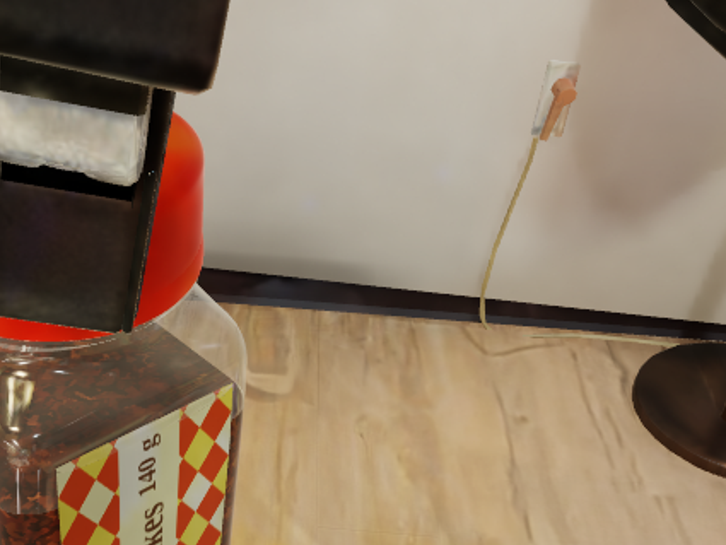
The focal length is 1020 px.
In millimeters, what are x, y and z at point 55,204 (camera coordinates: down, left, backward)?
(-8, 39, -126)

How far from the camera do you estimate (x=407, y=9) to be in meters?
1.661

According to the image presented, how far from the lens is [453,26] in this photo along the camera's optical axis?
1.678 metres

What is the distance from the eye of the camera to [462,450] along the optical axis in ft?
5.405

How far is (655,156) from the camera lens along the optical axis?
1.807 m

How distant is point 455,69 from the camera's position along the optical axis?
1.714 meters

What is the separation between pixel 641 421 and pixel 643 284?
29.1cm

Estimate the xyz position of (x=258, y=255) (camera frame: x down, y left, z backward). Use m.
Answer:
(-0.029, 0.194, -1.880)

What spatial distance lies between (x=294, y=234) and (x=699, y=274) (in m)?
0.737

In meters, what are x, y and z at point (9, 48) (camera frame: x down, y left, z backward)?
(-0.020, 0.032, -0.091)

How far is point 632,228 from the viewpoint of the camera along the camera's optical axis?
187.8 cm

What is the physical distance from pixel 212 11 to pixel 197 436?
0.116m

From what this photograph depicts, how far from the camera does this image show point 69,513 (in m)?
0.173

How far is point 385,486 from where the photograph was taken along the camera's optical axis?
5.091 ft

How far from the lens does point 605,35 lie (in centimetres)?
169.6
